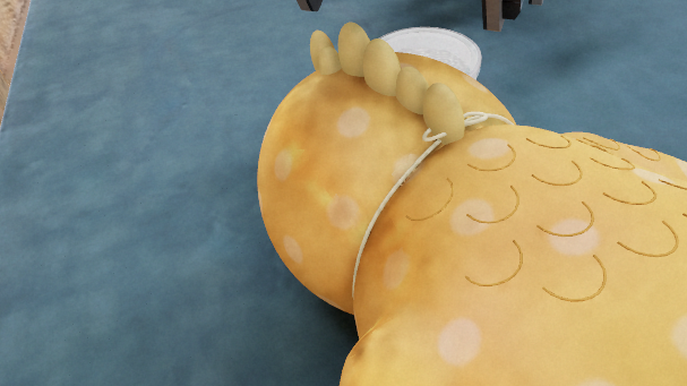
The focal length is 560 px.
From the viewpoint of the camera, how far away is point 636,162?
170 mm

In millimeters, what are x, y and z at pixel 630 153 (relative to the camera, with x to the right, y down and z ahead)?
(88, -12, 172)

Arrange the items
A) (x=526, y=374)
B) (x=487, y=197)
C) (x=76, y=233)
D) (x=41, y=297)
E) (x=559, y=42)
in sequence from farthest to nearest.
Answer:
1. (x=559, y=42)
2. (x=76, y=233)
3. (x=41, y=297)
4. (x=487, y=197)
5. (x=526, y=374)

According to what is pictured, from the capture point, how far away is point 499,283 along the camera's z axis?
117 mm

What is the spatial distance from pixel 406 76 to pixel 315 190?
0.042 meters

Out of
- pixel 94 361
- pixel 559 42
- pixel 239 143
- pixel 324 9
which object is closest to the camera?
pixel 94 361

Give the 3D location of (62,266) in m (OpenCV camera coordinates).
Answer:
(-0.128, 0.034, 0.254)

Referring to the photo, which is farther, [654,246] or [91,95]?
[91,95]

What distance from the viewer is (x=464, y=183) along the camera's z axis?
13.8cm

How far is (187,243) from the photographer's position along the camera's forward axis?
0.257 metres

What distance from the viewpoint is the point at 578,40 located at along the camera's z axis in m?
0.348

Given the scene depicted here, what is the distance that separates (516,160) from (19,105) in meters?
0.335

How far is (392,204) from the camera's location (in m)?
0.152

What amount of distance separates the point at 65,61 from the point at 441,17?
0.267 m

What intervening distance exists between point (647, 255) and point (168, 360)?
17.2 cm

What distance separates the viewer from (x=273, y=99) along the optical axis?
333 mm

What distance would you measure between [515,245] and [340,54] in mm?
83

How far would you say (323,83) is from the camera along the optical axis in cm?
17.6

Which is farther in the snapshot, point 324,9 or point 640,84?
point 324,9

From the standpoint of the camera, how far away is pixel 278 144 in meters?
0.177

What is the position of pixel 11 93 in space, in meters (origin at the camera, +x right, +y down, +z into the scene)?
(-0.221, -0.066, 0.366)

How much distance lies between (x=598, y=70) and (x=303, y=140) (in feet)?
0.752

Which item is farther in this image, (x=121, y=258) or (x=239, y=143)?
(x=239, y=143)
